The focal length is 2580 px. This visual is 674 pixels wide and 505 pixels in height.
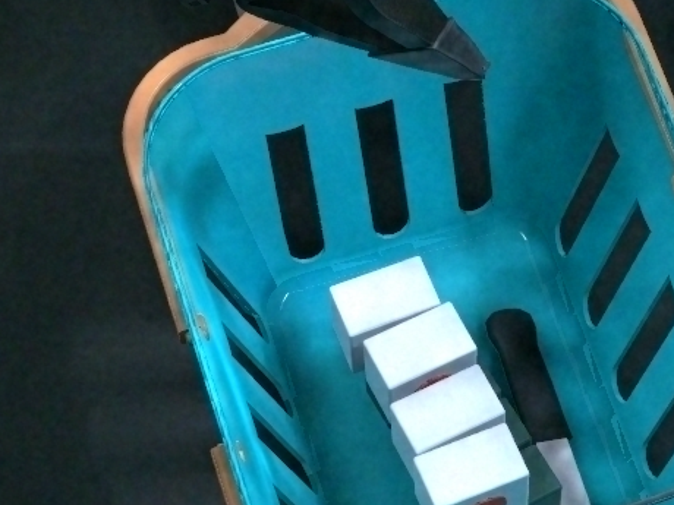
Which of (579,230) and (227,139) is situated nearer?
(227,139)

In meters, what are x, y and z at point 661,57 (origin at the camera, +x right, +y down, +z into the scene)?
(0.130, -0.078, 1.040)

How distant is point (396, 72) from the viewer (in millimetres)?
930

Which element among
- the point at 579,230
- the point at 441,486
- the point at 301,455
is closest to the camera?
the point at 441,486

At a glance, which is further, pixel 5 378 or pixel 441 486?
pixel 5 378

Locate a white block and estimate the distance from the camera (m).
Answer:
(472, 485), 0.880 m

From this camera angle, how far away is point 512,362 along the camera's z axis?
38.09 inches

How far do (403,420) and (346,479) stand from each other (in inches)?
2.99

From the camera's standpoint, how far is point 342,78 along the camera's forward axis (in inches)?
36.42

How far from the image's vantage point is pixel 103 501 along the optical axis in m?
0.963

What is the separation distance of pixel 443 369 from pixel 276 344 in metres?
0.099

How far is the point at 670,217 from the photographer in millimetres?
894

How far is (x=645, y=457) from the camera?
94.9 cm

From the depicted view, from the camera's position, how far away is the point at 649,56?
2.942 ft

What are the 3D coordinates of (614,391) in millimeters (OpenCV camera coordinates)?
(103, 52, 962)

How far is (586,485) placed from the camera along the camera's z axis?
955mm

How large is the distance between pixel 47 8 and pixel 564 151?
0.236 meters

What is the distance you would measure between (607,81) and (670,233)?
64mm
